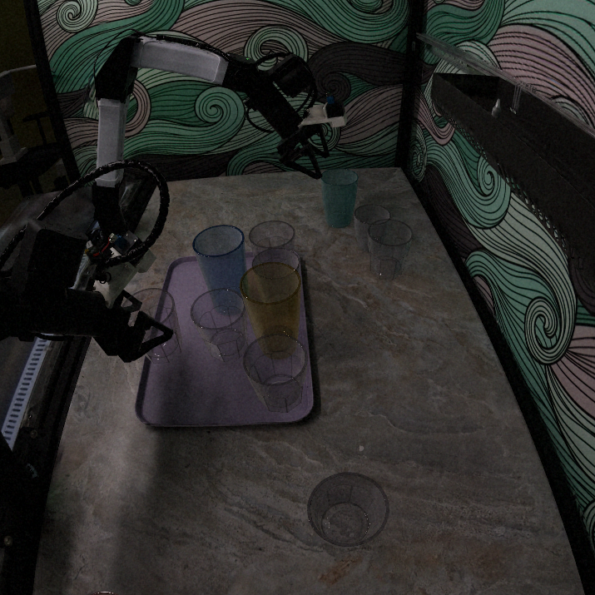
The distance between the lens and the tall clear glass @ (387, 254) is 679mm.
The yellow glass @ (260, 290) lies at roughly 588mm from the camera.
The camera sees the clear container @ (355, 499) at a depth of 431mm.
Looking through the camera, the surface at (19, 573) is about 357mm away.
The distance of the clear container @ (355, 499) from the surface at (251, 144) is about 939mm.
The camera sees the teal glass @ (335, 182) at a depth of 845mm.
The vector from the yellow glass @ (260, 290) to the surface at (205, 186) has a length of 557mm.
